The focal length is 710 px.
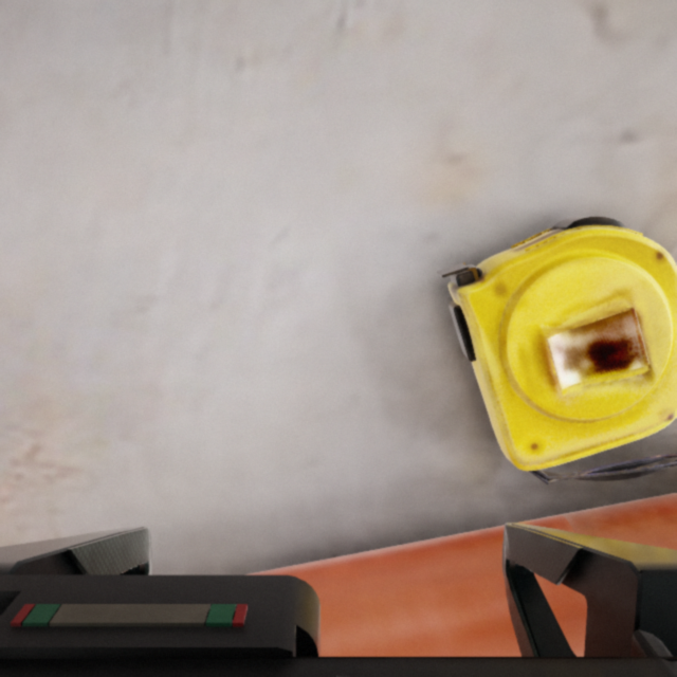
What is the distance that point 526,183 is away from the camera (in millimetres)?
272

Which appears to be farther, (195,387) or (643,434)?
(195,387)

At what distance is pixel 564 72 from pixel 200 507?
0.22 m

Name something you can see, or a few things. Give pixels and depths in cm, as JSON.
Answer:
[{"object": "yellow tape measure", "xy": [600, 308], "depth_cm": 23.8}]

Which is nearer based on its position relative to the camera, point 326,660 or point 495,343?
point 326,660

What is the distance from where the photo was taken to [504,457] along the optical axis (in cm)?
29.0

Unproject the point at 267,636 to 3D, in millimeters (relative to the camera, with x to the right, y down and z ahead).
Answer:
(-10, 41, 99)

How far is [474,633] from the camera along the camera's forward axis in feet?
0.79

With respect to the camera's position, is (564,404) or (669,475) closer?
(564,404)

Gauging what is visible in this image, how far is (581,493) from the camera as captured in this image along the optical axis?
29.2 cm

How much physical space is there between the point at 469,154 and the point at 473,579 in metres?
0.15

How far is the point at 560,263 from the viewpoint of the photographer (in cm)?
23.7

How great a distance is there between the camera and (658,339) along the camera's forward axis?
24.0cm

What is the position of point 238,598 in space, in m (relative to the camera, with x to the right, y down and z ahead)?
(-0.015, 0.040, 0.109)

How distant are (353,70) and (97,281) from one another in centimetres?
12.8

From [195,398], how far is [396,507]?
9.4cm

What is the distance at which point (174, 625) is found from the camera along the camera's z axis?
0.332 feet

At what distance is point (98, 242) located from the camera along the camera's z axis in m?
0.28
